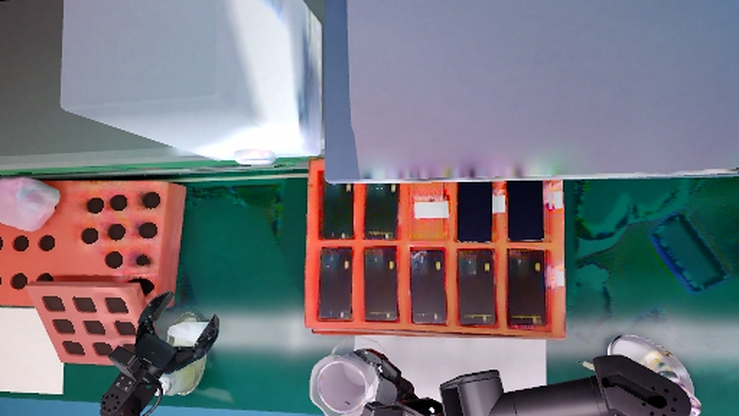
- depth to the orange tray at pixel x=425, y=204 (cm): 119.7
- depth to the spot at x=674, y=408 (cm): 71.5
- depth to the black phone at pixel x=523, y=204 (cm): 114.7
